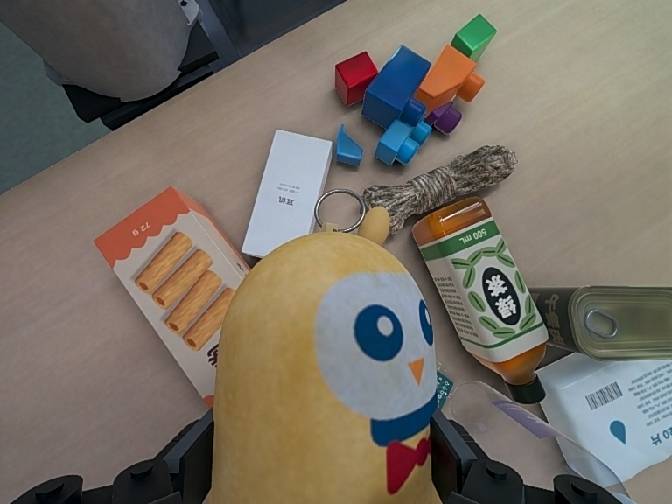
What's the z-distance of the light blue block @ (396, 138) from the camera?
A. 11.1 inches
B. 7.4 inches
A.
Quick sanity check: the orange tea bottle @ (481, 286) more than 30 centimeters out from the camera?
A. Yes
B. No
B.
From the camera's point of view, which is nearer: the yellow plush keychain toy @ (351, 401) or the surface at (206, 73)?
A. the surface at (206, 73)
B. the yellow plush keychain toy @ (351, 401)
B.
